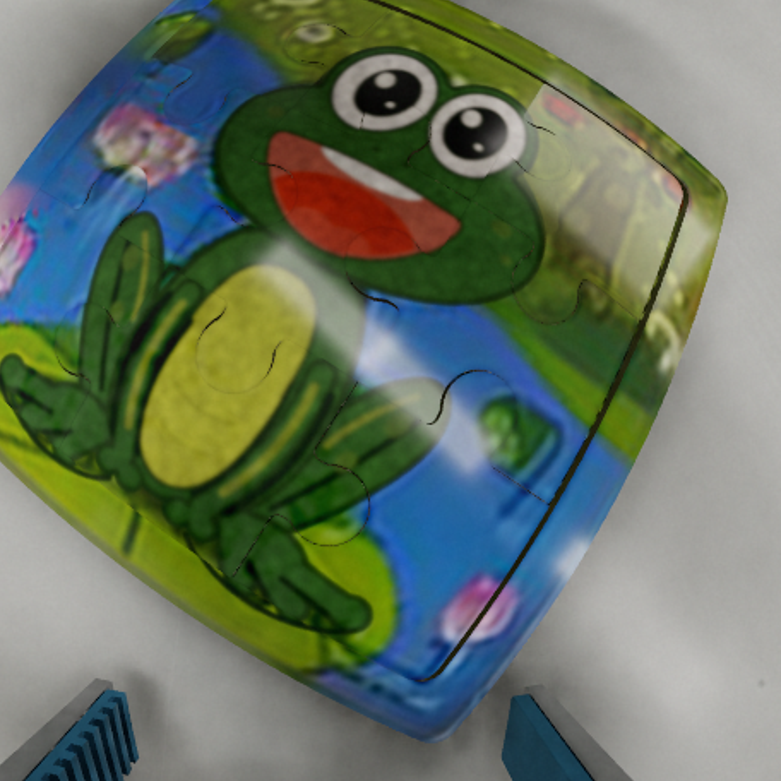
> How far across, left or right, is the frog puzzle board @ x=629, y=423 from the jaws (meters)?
0.061 right
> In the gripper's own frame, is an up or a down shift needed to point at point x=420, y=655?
up
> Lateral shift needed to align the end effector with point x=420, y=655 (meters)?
0.019 right
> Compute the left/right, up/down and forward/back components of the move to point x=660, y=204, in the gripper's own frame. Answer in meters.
0.077 right, 0.106 up, 0.008 forward
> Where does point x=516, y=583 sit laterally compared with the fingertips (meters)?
0.037 right
